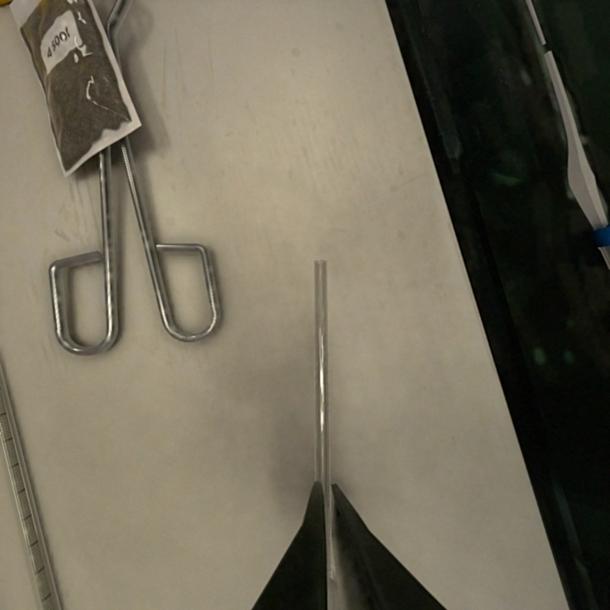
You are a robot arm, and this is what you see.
The segment joining the glass thermometer located at <41, 569> and the small bag located at <82, 87> has a length of 224 mm.
Going straight from point <234, 467> to point <546, 147> covers 229 mm.
The 3D distance between point <270, 291> and point <270, 469> comes to 91 mm.
As far as I can tell, the glass thermometer located at <41, 569> is 98 mm from the camera.
Relative to the camera, the small bag located at <82, 87> sits at a depth of 92 mm.
Measured in 3D, the distance from point <69, 457> to point <357, 339> is 158 mm.
